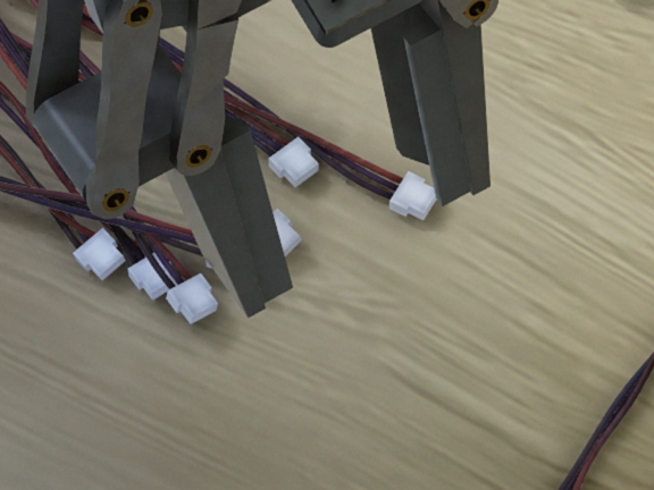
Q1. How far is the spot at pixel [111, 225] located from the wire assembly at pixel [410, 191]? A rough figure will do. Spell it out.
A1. Eight centimetres.

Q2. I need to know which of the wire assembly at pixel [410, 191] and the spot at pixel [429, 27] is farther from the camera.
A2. The wire assembly at pixel [410, 191].

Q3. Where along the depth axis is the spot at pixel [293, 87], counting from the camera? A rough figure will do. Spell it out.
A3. Eighty centimetres.

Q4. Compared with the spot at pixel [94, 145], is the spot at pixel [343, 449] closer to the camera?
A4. No.

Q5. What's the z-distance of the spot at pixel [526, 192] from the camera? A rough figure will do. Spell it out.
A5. Seventy-eight centimetres.

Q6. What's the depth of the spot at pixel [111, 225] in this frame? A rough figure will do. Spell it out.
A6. Seventy-seven centimetres.

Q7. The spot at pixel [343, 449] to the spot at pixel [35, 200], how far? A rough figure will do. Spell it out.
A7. Ten centimetres.

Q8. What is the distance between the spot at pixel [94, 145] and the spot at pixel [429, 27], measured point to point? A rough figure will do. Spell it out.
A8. Eight centimetres.

